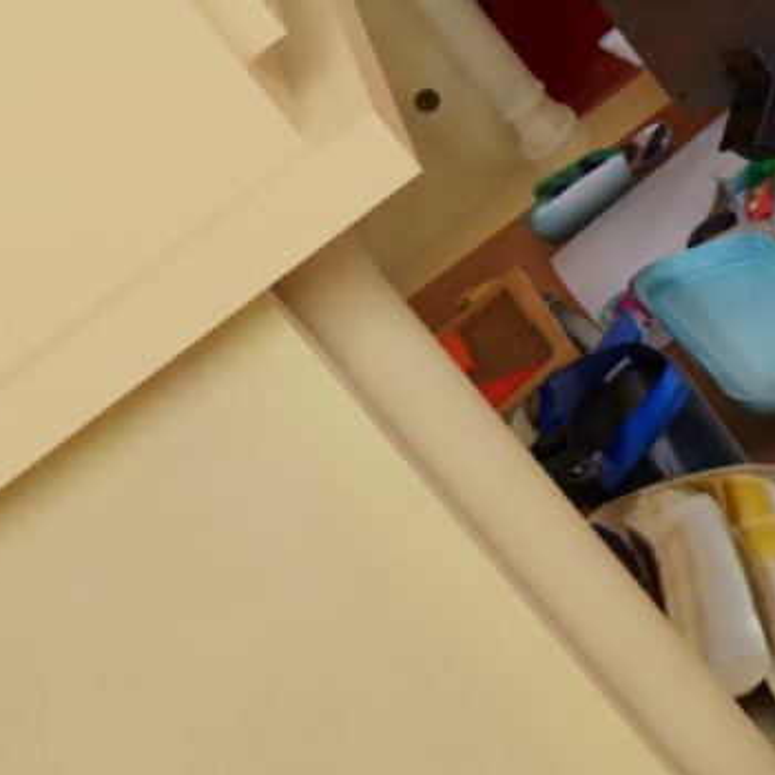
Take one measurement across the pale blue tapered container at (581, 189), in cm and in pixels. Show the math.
True size ≈ 6.4 cm
Edge pixels: (529, 227), (624, 159)
Size in pixels = √((624 − 529)² + (227 − 159)²) = 117 px
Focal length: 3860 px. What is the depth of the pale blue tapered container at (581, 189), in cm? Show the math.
Distance = focal length × true size / size in pixels = 3860 × 6.4 / 117 = 211.1 cm
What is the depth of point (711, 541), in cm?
133.1
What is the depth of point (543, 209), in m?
2.11
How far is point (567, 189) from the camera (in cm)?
210.5
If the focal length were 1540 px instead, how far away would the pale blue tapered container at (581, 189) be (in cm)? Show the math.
Distance = focal length × true size / size in pixels = 1540 × 6.4 / 117 = 84.2 cm
